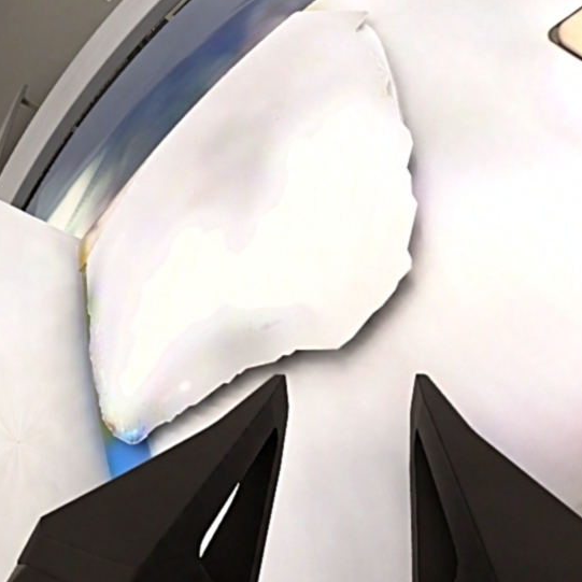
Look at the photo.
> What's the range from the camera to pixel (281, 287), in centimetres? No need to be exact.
I'd estimate 24 centimetres.
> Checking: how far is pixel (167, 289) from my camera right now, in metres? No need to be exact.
I'd say 0.31 metres.
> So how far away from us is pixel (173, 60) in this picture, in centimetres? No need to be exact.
It's 60 centimetres away.
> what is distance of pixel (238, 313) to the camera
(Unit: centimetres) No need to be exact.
I'd say 25 centimetres.
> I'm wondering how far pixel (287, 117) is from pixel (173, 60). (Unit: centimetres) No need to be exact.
Close to 45 centimetres.
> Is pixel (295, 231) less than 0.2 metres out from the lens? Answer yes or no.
No.
